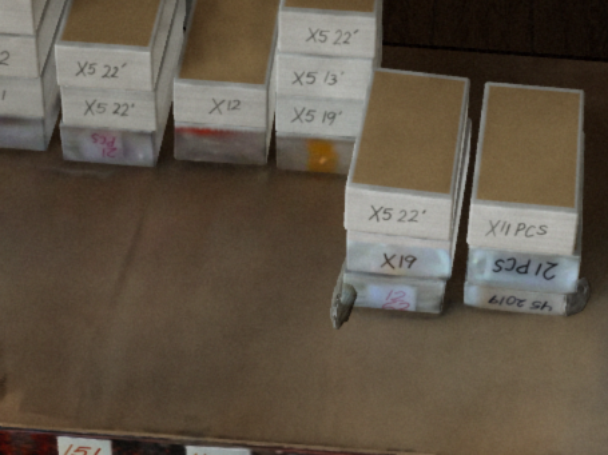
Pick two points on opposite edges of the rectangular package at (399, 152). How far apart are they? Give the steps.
True span ≈ 9.3 cm
Endpoints: (354, 146), (460, 160)
Span in the image = √((460 - 354)² + (160 - 146)²) = 107 px
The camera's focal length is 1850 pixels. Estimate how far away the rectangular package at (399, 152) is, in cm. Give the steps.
Distance from the camera = focal length × true span / span in the image = 1850 × 9.3 / 107 = 160.8 cm
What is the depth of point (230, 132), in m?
1.77
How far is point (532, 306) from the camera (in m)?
1.63
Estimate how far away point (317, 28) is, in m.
1.69
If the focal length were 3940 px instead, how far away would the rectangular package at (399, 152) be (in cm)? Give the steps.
Distance from the camera = focal length × true span / span in the image = 3940 × 9.3 / 107 = 342.4 cm
